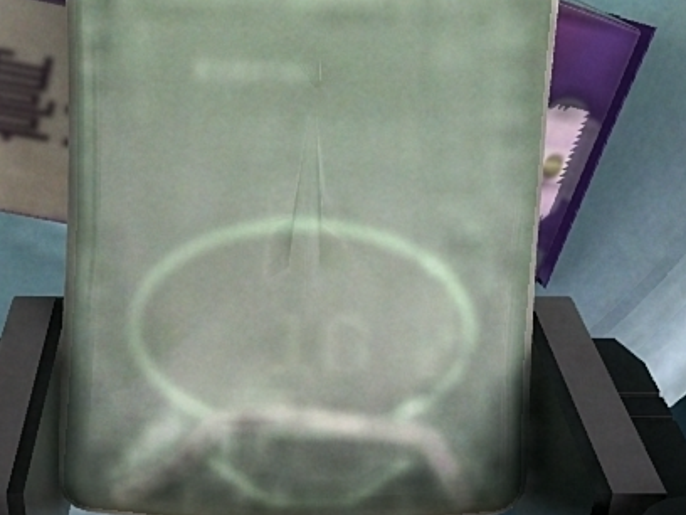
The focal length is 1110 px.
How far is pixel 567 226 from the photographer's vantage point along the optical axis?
0.232 meters

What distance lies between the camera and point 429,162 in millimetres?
121

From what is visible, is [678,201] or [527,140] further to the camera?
[678,201]

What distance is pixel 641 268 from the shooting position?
0.216 m

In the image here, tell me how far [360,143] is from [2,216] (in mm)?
171

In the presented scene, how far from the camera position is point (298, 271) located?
0.395 ft

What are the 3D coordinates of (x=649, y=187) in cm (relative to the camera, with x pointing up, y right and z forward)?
(1.4, 6.1, 23.0)

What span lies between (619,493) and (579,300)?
0.120 m

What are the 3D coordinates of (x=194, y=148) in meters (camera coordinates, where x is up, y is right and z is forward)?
(0.012, -0.016, 0.118)

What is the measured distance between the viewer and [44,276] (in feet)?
0.869

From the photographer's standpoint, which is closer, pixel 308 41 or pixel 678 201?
pixel 308 41

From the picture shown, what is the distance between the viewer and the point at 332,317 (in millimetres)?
121

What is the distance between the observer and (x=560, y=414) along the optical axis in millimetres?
116

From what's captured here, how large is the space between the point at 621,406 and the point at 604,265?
11.2 cm

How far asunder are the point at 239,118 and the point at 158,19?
13 mm

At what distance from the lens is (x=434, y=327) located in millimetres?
122

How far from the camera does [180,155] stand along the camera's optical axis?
0.118 m

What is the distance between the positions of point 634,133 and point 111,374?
0.156 meters

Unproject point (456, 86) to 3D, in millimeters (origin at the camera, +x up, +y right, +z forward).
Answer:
(18, 12, 121)
